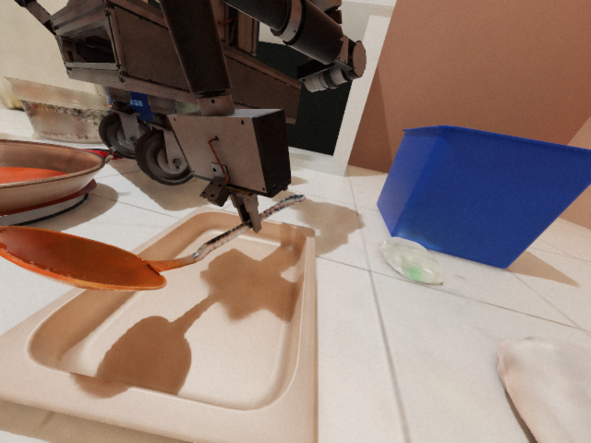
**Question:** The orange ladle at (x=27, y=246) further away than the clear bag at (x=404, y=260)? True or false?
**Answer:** false

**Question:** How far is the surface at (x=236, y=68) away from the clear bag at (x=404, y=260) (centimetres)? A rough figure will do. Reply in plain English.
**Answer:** Measured point to point, the surface at (x=236, y=68) and the clear bag at (x=404, y=260) are 63 cm apart.

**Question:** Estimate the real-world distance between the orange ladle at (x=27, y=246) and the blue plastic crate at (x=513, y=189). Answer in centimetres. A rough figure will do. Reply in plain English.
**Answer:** As the crow flies, the orange ladle at (x=27, y=246) to the blue plastic crate at (x=513, y=189) is 73 cm.

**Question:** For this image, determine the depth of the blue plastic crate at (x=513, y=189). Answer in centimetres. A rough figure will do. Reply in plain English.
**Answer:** Seen from the camera, the blue plastic crate at (x=513, y=189) lies at a depth of 41 cm.

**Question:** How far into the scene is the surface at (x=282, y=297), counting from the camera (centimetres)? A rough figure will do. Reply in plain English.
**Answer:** The surface at (x=282, y=297) lies at roughly 29 cm from the camera.

